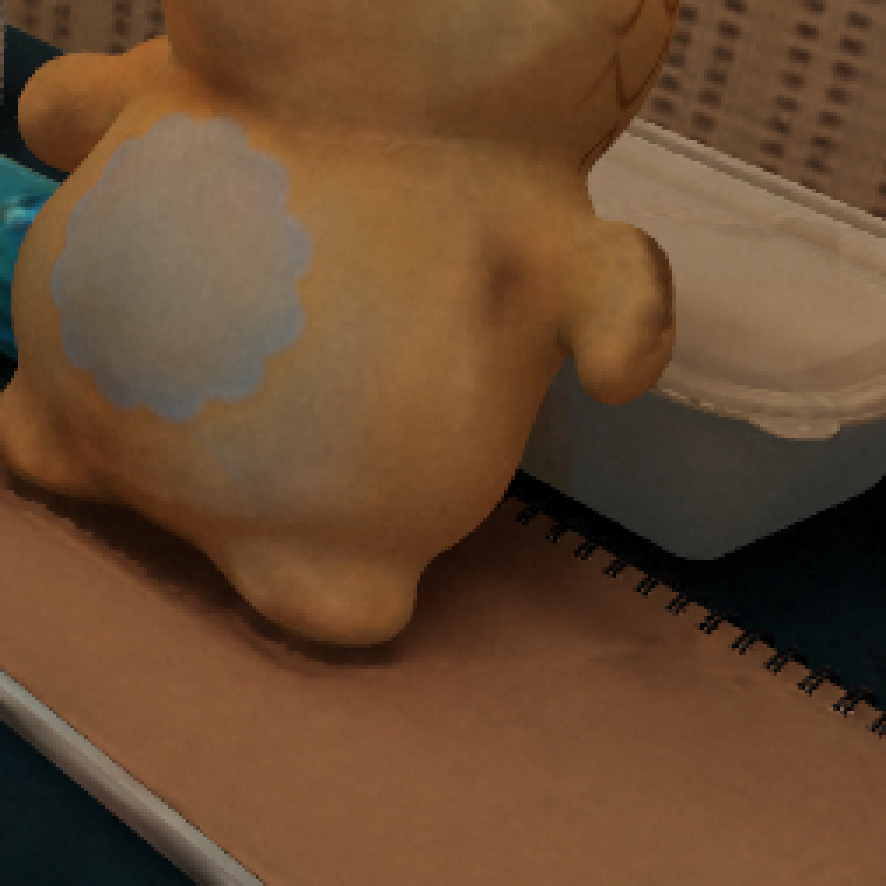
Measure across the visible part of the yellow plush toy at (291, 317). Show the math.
Actual span ≈ 13.7 cm
Endpoints: (11, 312), (675, 325)
Span in pixels = √((675 - 11)² + (325 - 312)²) = 664 px
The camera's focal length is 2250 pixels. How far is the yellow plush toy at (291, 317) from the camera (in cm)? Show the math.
Depth = focal length · actual span / span in pixels = 2250 · 13.7 / 664 = 46.4 cm
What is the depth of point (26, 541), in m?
0.48
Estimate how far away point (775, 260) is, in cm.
54.3
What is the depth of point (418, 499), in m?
0.43
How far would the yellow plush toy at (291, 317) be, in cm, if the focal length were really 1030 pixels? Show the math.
Depth = focal length · actual span / span in pixels = 1030 · 13.7 / 664 = 21.3 cm
